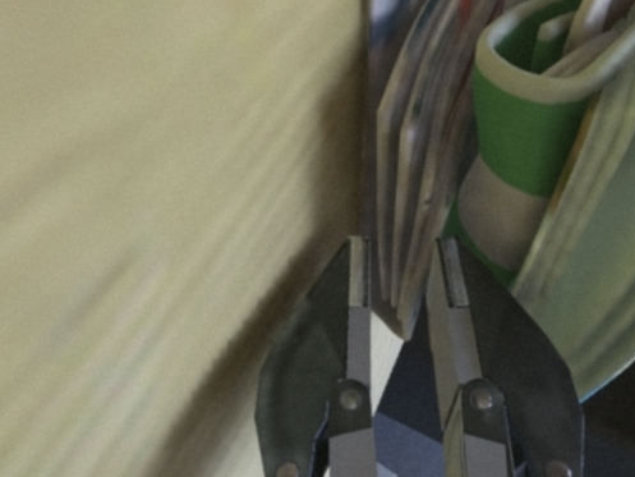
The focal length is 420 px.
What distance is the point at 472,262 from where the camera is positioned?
98 millimetres

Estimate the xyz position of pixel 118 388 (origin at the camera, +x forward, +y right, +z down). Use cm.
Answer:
(7.0, -2.9, 2.2)

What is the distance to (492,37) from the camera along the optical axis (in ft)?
0.26

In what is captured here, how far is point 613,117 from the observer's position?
6.8cm

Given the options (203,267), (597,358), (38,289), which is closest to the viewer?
(38,289)

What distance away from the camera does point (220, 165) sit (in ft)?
0.23

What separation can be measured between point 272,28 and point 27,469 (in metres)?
0.07

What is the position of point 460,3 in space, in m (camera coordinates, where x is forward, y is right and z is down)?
(0.108, 0.041, -0.068)

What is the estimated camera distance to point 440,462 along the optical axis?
1.19m

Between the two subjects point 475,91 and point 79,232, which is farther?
point 475,91

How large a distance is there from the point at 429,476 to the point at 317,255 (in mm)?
1266

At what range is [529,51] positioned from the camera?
9.6cm

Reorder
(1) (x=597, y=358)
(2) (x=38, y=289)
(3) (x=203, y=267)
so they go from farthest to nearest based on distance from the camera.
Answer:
1. (1) (x=597, y=358)
2. (3) (x=203, y=267)
3. (2) (x=38, y=289)

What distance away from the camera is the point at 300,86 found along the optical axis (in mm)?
83

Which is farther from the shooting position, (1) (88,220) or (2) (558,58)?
(2) (558,58)

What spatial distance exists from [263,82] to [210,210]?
0.02m

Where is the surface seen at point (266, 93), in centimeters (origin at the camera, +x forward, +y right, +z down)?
(7.4, -0.9, -2.6)

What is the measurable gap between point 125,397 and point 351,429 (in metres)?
0.04

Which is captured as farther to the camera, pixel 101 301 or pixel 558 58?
pixel 558 58

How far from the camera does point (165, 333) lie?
7.5cm

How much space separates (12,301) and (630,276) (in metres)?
0.10

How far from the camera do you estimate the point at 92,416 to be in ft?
0.22
